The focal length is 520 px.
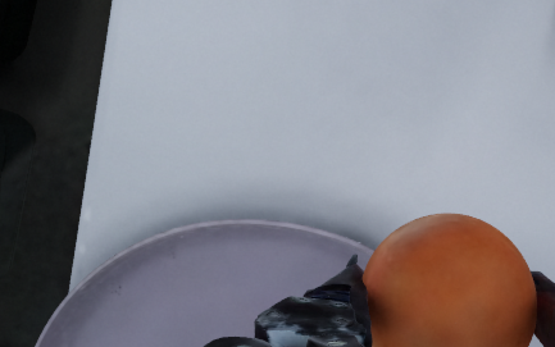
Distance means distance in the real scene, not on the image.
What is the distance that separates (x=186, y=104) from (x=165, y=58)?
0.085 feet

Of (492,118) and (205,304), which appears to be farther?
(205,304)

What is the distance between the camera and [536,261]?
25.3 cm

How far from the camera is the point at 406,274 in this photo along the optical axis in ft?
0.524

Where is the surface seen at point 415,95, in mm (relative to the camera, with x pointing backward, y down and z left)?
(-256, -39, -68)

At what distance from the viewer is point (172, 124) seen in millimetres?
282

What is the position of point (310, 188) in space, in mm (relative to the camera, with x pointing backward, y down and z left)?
(-272, 8, -17)

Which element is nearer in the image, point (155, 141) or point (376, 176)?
point (376, 176)

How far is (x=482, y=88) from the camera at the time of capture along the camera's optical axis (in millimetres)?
249

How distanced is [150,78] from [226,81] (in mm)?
41

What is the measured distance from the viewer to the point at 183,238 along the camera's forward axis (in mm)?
280

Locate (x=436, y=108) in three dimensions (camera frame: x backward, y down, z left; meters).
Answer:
(-0.254, -0.032, -0.078)

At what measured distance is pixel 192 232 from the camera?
275 millimetres

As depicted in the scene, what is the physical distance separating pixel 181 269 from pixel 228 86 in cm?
10.1

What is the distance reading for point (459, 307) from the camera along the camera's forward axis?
0.155 metres

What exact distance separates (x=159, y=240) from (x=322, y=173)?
0.090m

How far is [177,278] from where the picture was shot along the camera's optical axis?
286 millimetres

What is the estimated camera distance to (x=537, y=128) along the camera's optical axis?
24.6 centimetres

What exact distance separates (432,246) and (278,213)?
12.6cm

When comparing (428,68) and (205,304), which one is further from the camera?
(205,304)

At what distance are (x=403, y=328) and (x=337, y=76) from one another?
142mm
